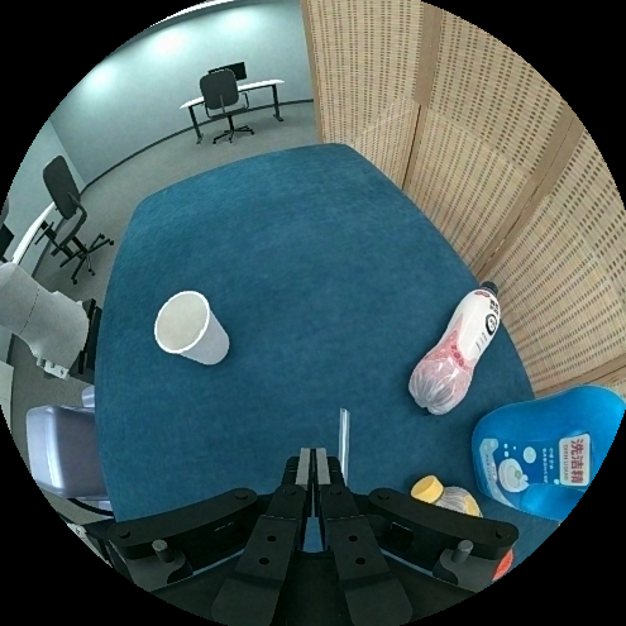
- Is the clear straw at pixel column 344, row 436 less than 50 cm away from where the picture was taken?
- Yes
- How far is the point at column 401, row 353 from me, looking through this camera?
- 27.2 cm
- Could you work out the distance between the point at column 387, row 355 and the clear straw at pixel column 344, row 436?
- 11.3 cm
